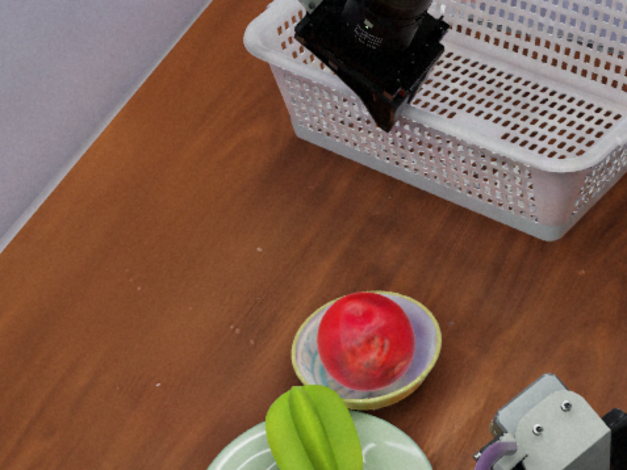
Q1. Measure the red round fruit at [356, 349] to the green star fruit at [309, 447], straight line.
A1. 0.10m.

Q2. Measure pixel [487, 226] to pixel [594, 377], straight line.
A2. 0.19m.

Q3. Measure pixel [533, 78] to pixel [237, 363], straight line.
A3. 0.39m.

